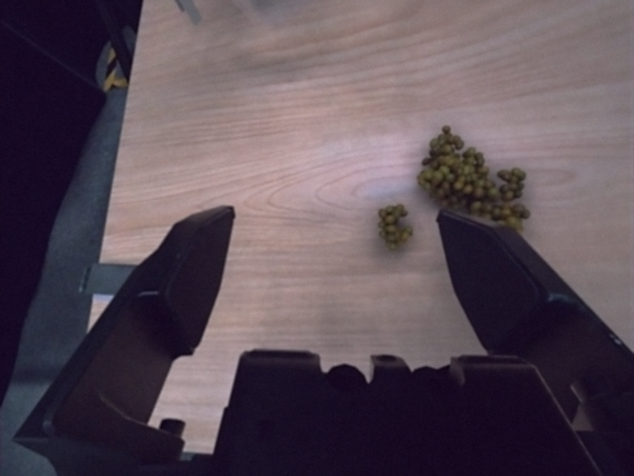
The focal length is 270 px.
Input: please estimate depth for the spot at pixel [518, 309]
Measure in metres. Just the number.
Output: 0.065
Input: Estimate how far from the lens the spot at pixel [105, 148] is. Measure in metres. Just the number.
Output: 1.063
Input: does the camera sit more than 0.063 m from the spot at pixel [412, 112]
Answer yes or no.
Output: Yes
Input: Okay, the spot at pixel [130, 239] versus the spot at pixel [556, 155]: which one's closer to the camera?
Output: spot at pixel [556, 155]
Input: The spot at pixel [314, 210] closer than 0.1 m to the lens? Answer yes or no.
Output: No
